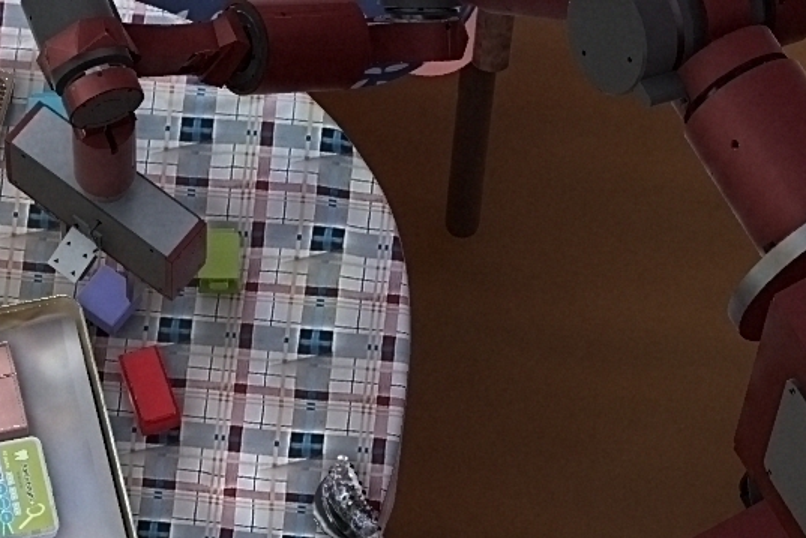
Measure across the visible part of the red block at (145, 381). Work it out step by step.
True size: about 6.7 cm
Opposite edges: (135, 350), (163, 431)
Size in the image = sqrt((163 - 135)^2 + (431 - 350)^2) = 86 px
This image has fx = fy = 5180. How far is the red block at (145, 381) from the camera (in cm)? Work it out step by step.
Distance from the camera = focal length * true size / size in the image = 5180 * 6.7 / 86 = 403.6 cm
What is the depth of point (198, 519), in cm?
402.4
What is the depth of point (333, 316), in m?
4.087
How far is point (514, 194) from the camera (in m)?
4.732
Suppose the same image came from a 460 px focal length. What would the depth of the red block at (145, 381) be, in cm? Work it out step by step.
Distance from the camera = focal length * true size / size in the image = 460 * 6.7 / 86 = 35.8 cm
